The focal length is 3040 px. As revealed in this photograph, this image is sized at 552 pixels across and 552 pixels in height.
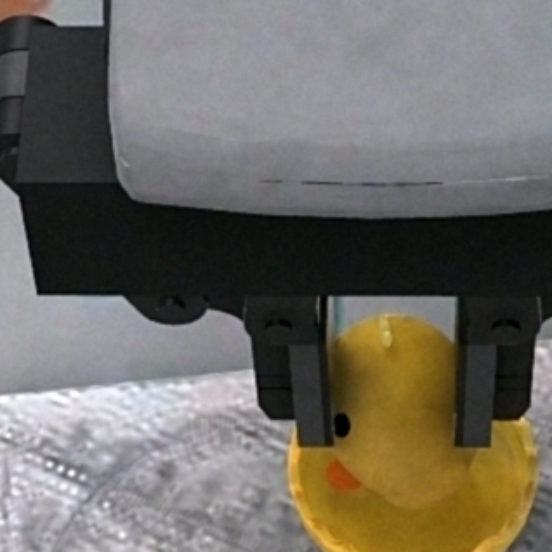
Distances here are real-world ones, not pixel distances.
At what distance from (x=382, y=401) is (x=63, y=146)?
18.0 centimetres

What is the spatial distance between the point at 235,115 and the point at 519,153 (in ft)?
0.110

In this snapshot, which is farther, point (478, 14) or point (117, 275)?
point (117, 275)

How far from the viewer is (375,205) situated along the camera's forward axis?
361 millimetres

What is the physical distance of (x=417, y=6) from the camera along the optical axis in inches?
13.99

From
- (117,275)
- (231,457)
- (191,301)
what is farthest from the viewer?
(231,457)

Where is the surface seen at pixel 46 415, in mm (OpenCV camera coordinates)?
(-46, 28, 605)

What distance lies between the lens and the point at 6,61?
0.486m

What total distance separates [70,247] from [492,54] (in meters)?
0.066

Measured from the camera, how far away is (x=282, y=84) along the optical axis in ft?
1.160

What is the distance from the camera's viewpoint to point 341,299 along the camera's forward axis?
628 mm

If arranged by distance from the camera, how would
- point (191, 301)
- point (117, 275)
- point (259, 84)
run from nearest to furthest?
point (259, 84), point (117, 275), point (191, 301)

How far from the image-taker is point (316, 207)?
362mm

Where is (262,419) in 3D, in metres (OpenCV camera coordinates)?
(-0.003, 0.028, 0.603)

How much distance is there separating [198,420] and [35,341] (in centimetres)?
4.2

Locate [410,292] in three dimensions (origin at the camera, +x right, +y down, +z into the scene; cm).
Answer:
(1.7, 0.2, 39.4)

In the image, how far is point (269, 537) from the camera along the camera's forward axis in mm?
587

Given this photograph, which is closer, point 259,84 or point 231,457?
point 259,84

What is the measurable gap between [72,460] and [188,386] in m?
0.028

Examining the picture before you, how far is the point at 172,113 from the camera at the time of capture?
35.5 centimetres

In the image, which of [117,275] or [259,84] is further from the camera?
[117,275]

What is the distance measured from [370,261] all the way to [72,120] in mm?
42

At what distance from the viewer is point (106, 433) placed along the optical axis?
60.2 centimetres
